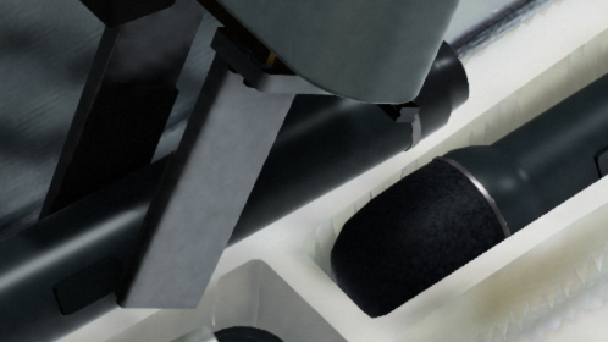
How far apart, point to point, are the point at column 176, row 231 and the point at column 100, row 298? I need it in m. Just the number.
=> 0.03
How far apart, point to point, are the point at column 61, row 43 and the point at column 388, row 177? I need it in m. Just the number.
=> 0.13
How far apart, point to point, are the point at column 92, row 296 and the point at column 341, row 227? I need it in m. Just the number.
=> 0.21
